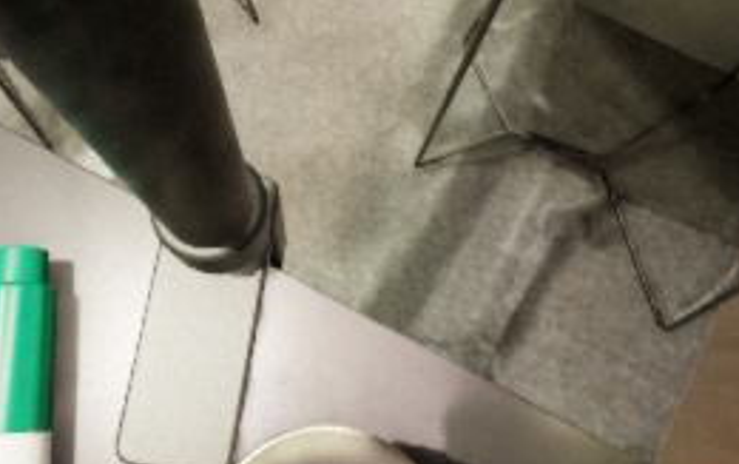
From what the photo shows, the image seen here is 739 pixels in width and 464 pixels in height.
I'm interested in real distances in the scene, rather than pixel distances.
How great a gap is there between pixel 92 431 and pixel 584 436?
123 millimetres

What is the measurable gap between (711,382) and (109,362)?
3.342 feet

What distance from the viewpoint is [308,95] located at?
1.080 m

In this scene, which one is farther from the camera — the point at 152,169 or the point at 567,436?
the point at 567,436

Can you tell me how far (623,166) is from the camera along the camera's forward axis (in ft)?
3.606

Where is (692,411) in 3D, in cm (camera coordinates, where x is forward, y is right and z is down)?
(96.9, 48.6, 27.3)

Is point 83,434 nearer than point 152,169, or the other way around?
point 152,169

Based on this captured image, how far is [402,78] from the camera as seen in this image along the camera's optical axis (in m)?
1.104

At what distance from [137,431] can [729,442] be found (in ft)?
3.031

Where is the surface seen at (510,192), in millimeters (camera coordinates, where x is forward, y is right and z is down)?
(1069, 240, -71)

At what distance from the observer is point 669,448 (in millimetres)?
970

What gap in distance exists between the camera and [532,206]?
1.066 meters

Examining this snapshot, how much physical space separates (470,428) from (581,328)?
3.057 ft

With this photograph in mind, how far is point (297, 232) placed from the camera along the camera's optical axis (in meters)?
1.017

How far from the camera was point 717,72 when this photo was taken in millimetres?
1161

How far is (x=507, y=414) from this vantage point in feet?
0.506

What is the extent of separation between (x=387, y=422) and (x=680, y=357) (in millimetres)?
1017

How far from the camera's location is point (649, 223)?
3.534 ft

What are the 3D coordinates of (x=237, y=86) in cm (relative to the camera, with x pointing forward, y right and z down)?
(107.2, -24.9, -26.9)

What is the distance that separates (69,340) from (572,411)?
965 millimetres
